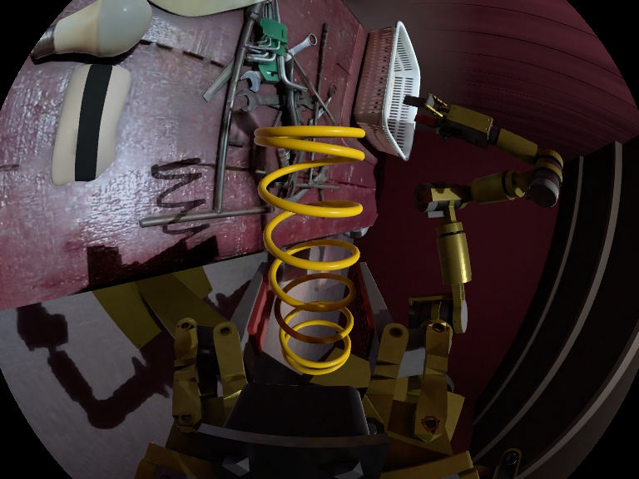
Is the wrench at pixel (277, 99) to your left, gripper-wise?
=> Yep.
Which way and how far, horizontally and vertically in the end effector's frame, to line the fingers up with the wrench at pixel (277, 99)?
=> 5.3 cm left and 14.0 cm up.
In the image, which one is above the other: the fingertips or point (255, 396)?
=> The fingertips.
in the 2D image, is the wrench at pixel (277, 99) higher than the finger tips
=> Yep.
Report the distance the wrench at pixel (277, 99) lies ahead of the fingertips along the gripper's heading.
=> About 20.5 cm.
